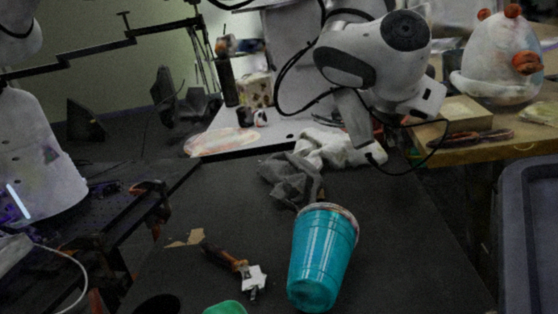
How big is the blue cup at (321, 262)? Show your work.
Real size: about 14.6 cm
Opposite edges: (316, 313), (328, 202)
Size in pixels = sqrt((328 - 316)^2 + (313 - 202)^2) = 112 px
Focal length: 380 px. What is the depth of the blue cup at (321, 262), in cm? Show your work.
Distance from the camera = focal length * real size / size in pixels = 380 * 14.6 / 112 = 49.5 cm
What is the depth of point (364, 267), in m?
0.537
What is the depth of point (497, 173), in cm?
198.5
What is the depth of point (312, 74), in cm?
137.8
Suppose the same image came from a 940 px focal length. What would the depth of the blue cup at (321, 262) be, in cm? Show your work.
Distance from the camera = focal length * real size / size in pixels = 940 * 14.6 / 112 = 122.5 cm
